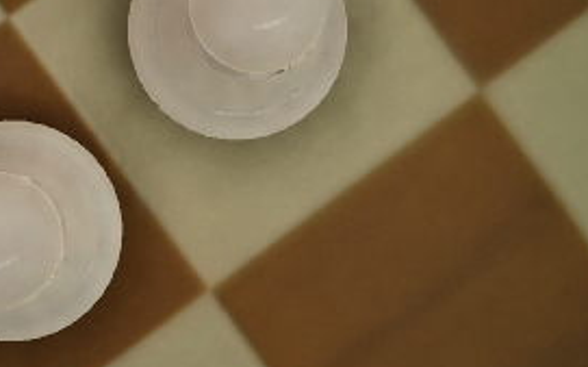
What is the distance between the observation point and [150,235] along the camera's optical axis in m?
0.113

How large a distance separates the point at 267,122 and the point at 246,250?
0.035 ft

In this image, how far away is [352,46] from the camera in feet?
0.376

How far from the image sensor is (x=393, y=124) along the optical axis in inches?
4.52

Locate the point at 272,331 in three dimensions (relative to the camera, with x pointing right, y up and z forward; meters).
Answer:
(-0.002, -0.011, 0.114)

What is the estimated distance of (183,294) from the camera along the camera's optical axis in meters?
0.113

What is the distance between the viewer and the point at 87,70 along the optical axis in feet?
0.368

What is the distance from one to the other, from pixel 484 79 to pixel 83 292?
0.034 meters

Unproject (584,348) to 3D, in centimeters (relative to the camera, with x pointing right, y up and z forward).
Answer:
(2.2, -1.2, 11.7)

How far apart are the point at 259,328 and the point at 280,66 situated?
0.028 metres

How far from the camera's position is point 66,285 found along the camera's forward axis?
106 millimetres

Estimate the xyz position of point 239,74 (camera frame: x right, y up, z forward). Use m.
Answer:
(-0.004, 0.007, 0.098)

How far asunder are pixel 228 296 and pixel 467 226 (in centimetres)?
1.9

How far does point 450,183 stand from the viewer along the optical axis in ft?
0.379

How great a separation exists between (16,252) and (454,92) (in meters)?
0.041

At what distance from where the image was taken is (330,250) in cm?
11.4

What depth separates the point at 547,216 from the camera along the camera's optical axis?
4.58 inches
